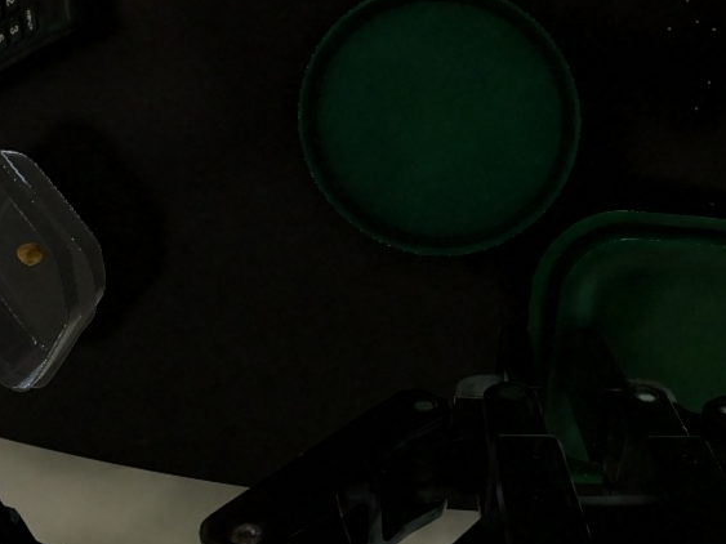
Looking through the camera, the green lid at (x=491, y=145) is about 17.8 cm away.
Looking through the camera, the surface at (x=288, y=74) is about 19.0 cm away.
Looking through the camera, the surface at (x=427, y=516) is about 11.8 cm away.
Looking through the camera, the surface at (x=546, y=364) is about 16.8 cm away.
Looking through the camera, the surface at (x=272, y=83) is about 19.2 cm away.
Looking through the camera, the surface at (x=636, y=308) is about 15.7 cm away.
